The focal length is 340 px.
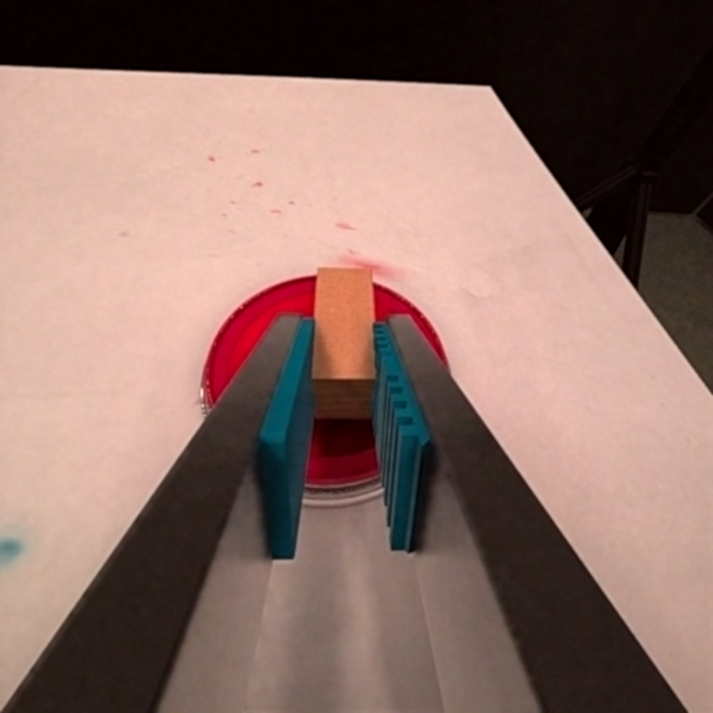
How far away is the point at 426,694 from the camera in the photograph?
3.06 inches

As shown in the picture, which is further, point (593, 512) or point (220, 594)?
point (593, 512)

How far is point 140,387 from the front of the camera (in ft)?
0.384

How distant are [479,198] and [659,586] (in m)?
0.182

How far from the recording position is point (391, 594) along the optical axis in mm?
88

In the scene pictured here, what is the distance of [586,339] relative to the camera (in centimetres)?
14.0

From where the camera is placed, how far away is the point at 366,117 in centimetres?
24.2

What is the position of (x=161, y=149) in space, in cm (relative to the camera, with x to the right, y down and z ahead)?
(-11.6, -12.2, 20.4)

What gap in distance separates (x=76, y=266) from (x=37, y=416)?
7.1 cm

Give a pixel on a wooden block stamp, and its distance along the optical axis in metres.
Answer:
(351, 304), 0.086 metres

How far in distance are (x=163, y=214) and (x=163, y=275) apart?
1.74 inches

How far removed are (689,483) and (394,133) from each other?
0.240 m

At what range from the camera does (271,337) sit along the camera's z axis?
0.218ft

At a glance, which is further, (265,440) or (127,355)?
(127,355)

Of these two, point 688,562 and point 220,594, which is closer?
point 220,594

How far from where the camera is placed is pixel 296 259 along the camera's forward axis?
0.516 feet

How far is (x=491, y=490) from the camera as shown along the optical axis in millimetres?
32

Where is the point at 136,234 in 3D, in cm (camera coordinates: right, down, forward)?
(-10.3, -5.7, 16.1)
